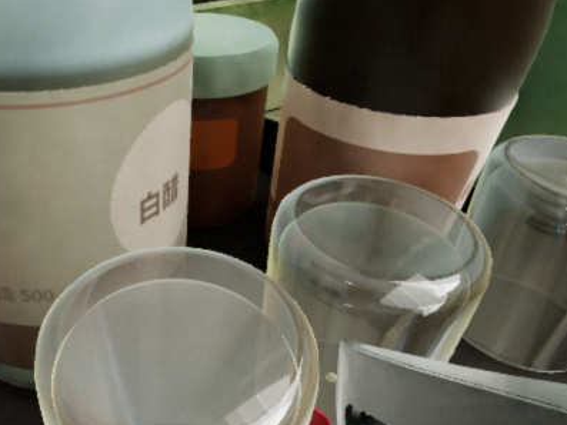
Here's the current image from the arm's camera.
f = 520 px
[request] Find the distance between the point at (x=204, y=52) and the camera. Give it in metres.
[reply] 0.192 m
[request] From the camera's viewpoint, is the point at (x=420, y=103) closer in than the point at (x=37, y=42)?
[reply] no
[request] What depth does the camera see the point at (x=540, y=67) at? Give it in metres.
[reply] 0.207 m
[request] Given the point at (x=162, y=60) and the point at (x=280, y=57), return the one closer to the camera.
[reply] the point at (x=162, y=60)
